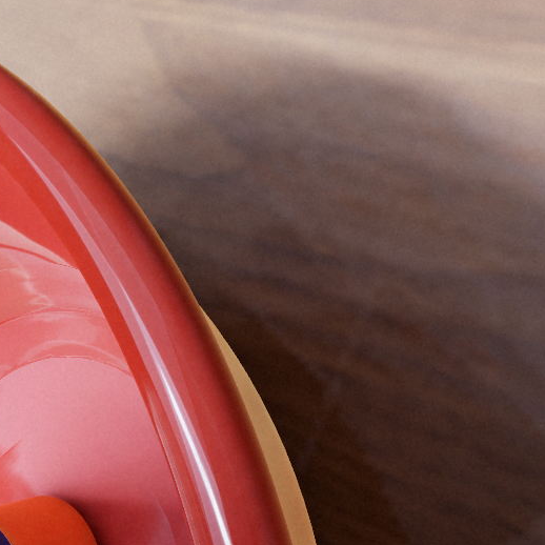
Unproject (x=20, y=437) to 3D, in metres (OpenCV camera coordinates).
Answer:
(-0.045, 0.029, 0.149)

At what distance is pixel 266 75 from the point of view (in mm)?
146

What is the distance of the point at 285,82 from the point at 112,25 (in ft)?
0.149

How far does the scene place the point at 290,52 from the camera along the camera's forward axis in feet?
0.473

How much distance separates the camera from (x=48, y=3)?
0.178m

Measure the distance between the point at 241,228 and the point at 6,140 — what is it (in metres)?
0.075

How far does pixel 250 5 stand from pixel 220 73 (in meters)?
0.013

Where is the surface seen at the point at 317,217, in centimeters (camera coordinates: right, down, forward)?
(0.8, -0.9, 13.9)

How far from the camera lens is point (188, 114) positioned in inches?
6.11

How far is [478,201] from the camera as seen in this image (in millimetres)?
124

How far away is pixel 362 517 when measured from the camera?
0.427ft

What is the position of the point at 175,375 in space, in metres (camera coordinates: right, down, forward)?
(-0.007, 0.008, 0.062)

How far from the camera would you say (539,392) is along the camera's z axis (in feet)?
0.384

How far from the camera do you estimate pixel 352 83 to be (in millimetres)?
137

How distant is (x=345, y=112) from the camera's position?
0.451 ft

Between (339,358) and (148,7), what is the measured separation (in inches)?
3.18
